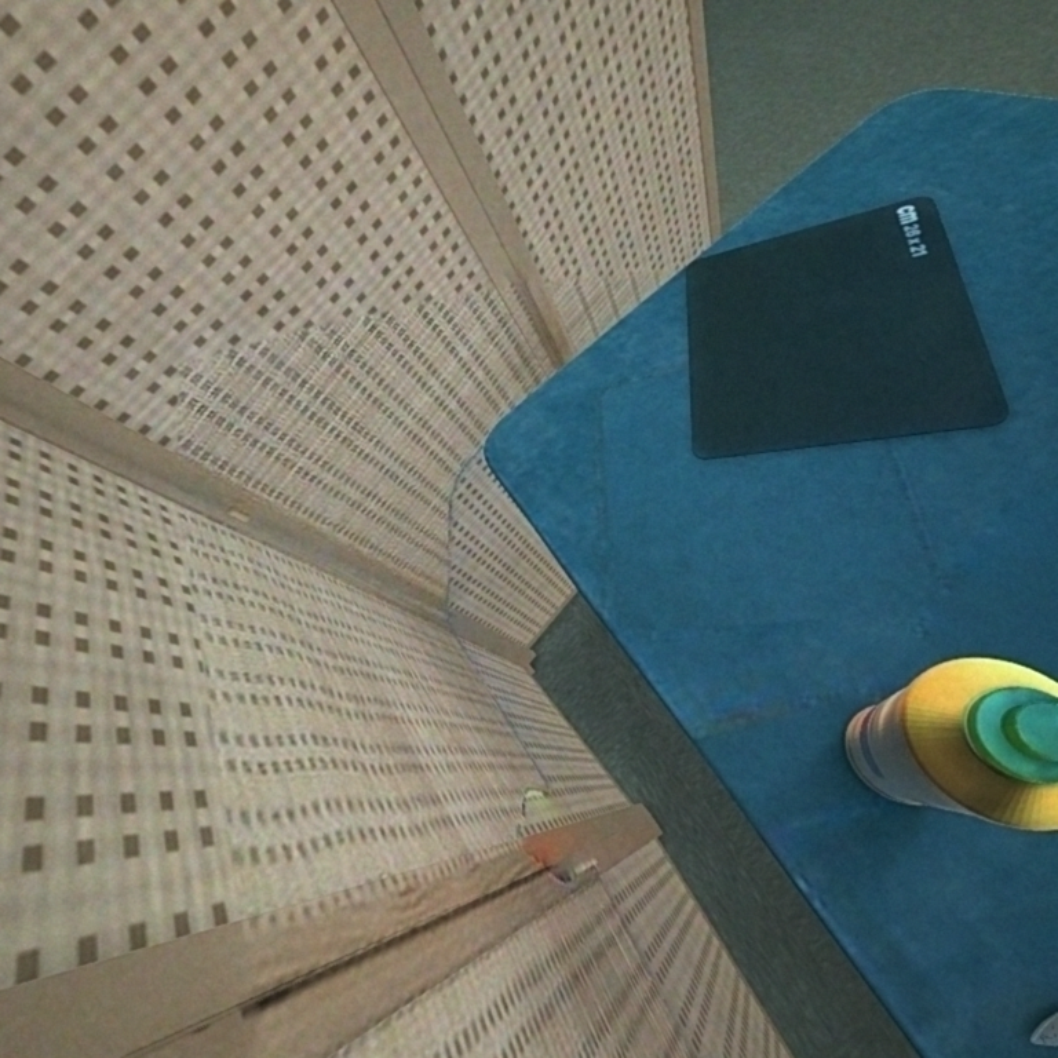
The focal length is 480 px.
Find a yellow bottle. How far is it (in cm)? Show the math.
Position in the image: (907, 729)
Endpoints: (951, 661), (951, 809)
Size in the image = 809 − 661 = 148 px
Physical size ≈ 6.5 cm
Distance from the camera = focal length × physical size / size in the image = 480 × 6.5 / 148 = 21.1 cm
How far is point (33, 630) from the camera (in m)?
0.270
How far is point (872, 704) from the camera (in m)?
0.352
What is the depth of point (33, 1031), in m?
0.163
